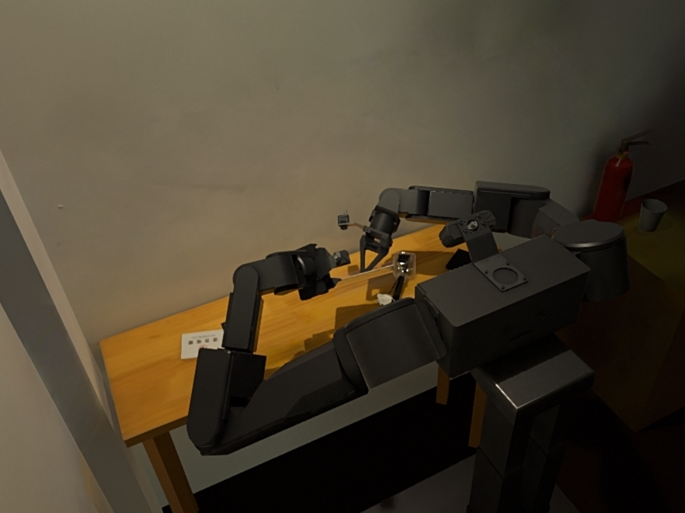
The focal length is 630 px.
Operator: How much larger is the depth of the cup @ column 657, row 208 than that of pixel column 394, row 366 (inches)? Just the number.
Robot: 38.4
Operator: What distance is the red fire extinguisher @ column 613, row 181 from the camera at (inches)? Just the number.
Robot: 72.7
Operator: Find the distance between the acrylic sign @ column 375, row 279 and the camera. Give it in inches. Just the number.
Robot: 57.4
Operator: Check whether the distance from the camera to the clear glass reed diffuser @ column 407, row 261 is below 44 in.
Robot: no
